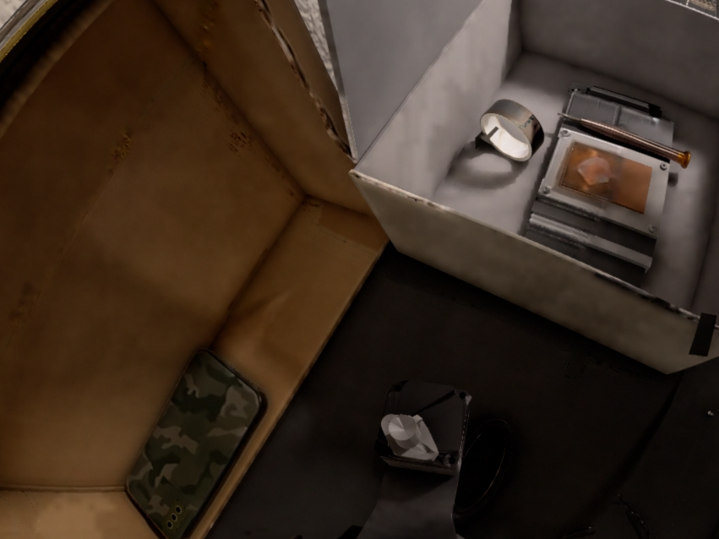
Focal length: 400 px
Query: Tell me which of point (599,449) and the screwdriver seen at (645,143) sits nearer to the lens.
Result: point (599,449)
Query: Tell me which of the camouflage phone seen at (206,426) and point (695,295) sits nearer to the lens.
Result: point (695,295)
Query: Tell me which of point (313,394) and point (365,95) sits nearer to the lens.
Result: point (365,95)
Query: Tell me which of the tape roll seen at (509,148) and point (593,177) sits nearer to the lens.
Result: point (593,177)
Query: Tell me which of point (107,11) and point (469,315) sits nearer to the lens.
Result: point (107,11)
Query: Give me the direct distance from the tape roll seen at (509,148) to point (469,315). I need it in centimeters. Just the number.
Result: 13
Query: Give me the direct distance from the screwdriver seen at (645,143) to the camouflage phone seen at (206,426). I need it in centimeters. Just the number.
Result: 38
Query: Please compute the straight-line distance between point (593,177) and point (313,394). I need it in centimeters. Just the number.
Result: 24
